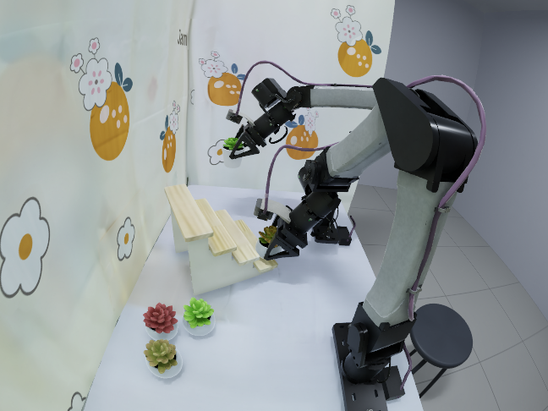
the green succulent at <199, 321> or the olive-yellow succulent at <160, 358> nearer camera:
the olive-yellow succulent
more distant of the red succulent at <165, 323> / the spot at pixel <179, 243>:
the spot at pixel <179, 243>
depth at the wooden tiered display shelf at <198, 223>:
43.5 centimetres
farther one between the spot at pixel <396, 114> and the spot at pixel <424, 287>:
the spot at pixel <424, 287>
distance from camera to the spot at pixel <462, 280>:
164.2 centimetres
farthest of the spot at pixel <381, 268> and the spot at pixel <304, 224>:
the spot at pixel <304, 224>
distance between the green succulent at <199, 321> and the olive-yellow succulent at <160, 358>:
10.9 centimetres
